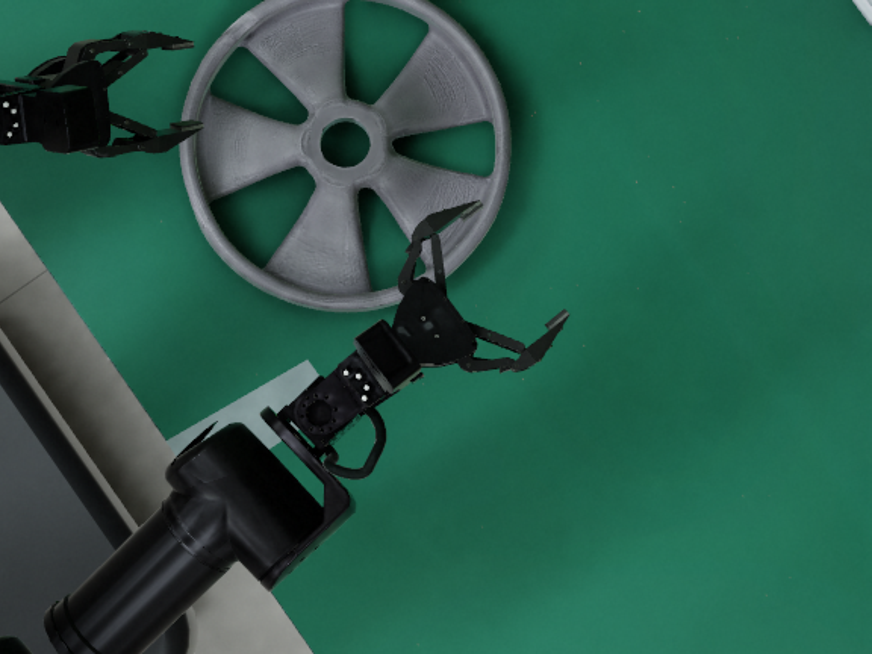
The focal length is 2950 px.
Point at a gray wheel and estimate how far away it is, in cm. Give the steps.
Position in the image: (279, 37)
Endpoints: (180, 155), (511, 155)
Span in pixels = 511 - 180 = 331 px
Actual span ≈ 29.1 cm
Distance = focal length · actual span / span in pixels = 2950 · 29.1 / 331 = 259.4 cm
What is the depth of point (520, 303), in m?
2.619
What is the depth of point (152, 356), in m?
2.626
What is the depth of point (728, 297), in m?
2.613
